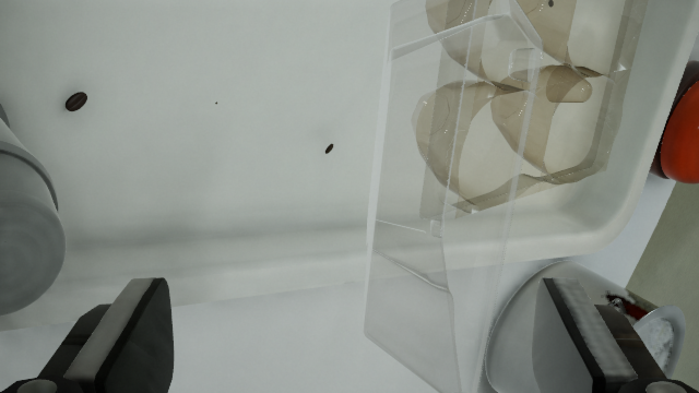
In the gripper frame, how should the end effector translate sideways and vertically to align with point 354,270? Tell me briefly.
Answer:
Shift 1mm to the right and 54mm down.
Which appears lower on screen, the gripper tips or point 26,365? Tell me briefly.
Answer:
Point 26,365 is lower in the image.
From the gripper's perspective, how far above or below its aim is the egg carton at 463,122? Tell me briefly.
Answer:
32mm up.
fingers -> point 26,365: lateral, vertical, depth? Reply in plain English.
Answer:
110mm to the left, 69mm down and 89mm forward in the hand's frame.
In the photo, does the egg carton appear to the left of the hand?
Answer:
No
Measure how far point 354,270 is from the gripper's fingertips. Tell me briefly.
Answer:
My estimate: 143mm.
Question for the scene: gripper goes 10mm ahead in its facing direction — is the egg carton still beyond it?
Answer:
Yes
